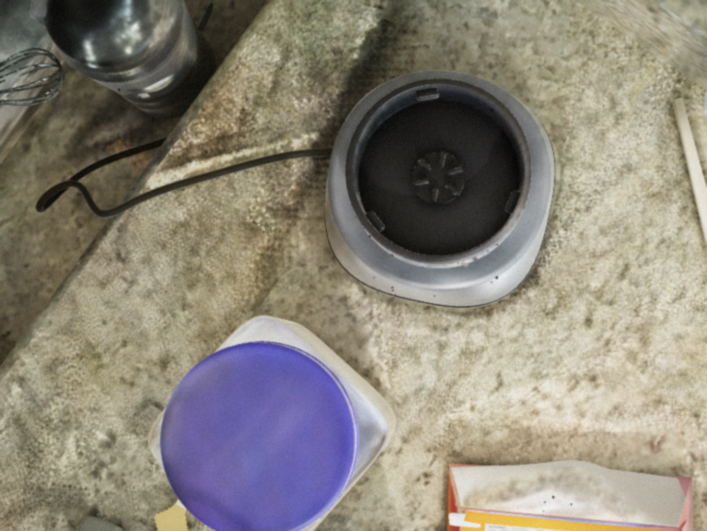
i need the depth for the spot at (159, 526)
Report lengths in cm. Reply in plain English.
In camera coordinates, the spot at (159, 526) has a depth of 90.5 cm.
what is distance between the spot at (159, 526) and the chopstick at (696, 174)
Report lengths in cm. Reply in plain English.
The distance from the spot at (159, 526) to the chopstick at (696, 174) is 45.1 cm.
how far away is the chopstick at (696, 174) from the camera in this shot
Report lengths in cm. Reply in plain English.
The chopstick at (696, 174) has a depth from the camera of 89.1 cm.
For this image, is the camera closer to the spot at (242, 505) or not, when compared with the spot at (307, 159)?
yep
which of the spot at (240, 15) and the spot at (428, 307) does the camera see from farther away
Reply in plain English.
Comparing the spot at (428, 307) and the spot at (240, 15), the more distant object is the spot at (240, 15).
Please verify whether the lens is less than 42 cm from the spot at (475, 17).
nope
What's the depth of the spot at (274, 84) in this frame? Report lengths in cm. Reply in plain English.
Along the camera's viewing axis, the spot at (274, 84) is 92.5 cm out.
